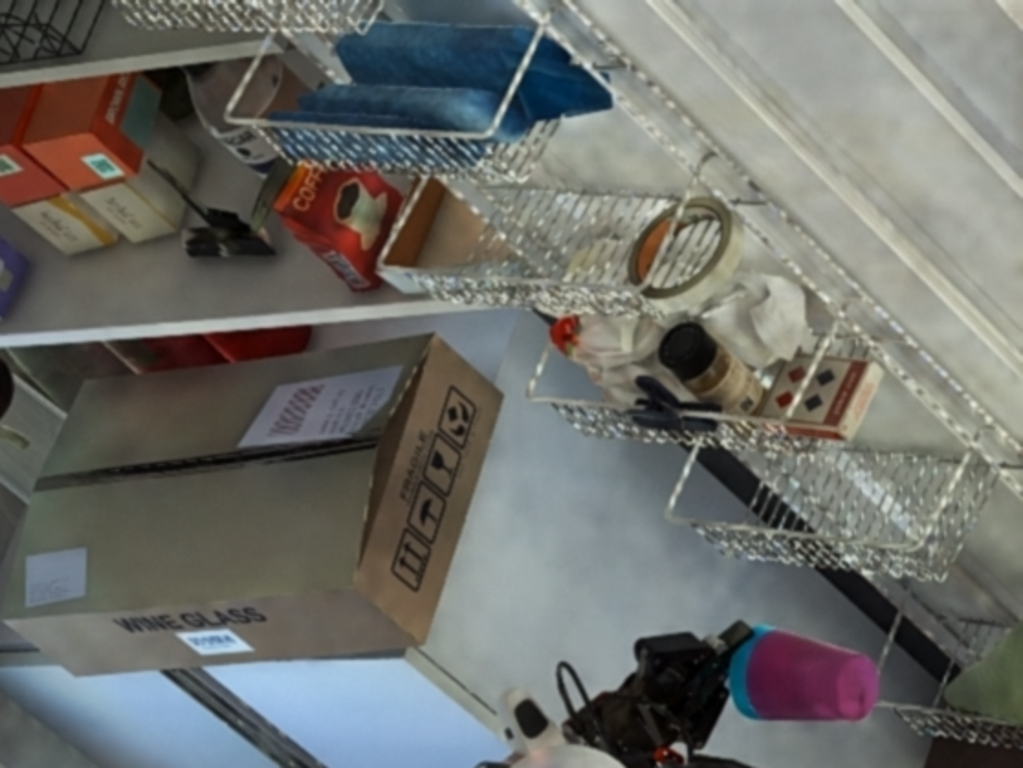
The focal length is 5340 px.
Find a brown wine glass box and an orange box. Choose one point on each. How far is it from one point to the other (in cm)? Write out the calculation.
Brown wine glass box: pixel (362, 462), depth ≈ 501.1 cm
Orange box: pixel (105, 114), depth ≈ 480.0 cm
Gap in the image plane ≈ 38.8 cm
Depth gap = 501.1 − 480.0 = 21.1 cm
Distance = √(gap in the image plane² + depth gap²) = √(38.8² + 21.1²) = 44.2 cm
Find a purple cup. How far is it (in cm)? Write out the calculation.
Pixel: (759, 679)
Opposite edges: (729, 672), (877, 675)
Size in the image = √((877 − 729)² + (675 − 672)²) = 148 px
Real size ≈ 12.3 cm
Distance from the camera = focal length × real size / size in the image = 5340 × 12.3 / 148 = 443.8 cm
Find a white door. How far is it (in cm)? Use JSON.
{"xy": [814, 94], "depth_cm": 381.4}
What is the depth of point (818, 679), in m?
4.383
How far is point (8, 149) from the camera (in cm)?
483.4
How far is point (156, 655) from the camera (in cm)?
523.2
